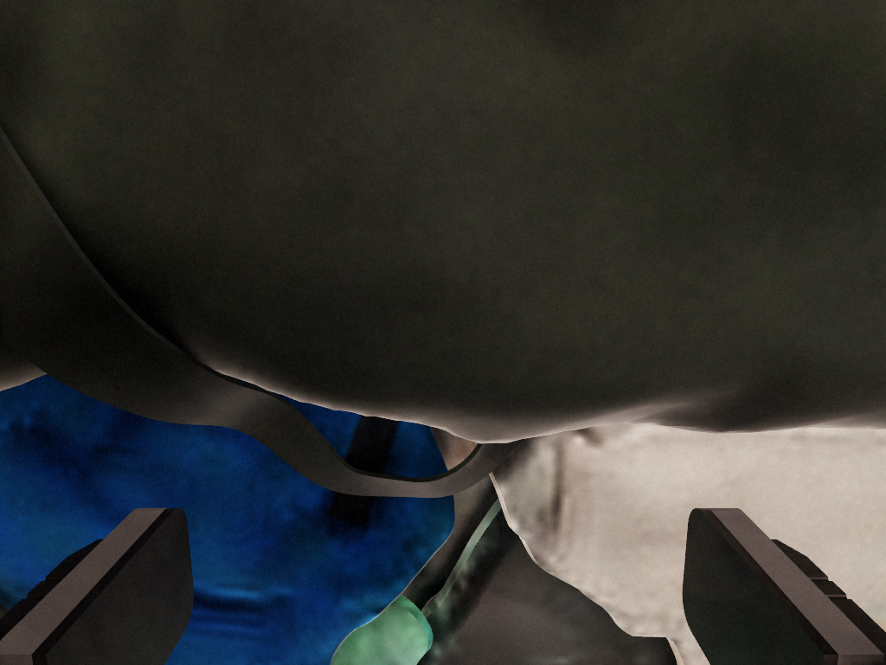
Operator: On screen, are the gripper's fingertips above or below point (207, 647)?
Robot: above
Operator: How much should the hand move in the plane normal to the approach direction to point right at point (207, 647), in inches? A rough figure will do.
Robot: 2 inches to the left, then 2 inches down
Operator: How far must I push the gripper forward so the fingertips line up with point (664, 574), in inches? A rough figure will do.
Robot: about 1 inch
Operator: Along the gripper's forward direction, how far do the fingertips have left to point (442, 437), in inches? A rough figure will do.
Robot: about 2 inches
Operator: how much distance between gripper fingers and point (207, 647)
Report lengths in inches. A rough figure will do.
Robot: about 4 inches
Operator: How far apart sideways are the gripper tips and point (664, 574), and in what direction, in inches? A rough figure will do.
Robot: 2 inches to the right
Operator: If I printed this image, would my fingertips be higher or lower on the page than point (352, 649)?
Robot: higher
